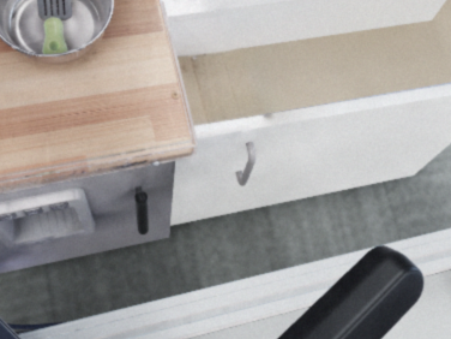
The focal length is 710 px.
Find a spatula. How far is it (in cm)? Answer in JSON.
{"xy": [53, 35], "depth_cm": 70.6}
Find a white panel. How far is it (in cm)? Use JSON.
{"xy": [372, 137], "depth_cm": 99.6}
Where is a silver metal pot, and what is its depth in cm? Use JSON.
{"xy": [4, 11], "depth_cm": 71.1}
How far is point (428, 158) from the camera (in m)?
1.21
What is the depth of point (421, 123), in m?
0.99
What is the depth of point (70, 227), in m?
0.94
